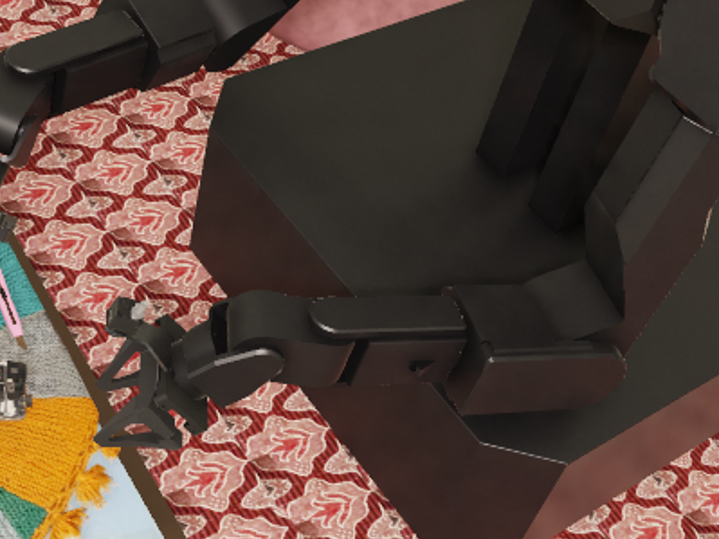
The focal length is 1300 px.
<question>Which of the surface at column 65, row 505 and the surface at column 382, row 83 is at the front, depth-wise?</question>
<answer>The surface at column 65, row 505.</answer>
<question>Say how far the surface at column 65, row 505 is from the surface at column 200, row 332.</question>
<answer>It's about 0.24m.</answer>
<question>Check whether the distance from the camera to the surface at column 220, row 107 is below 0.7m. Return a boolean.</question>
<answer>False</answer>
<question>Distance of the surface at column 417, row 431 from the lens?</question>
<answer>Close to 1.34m.</answer>
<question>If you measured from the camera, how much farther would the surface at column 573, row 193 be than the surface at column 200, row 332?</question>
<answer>Around 0.27m deeper.</answer>
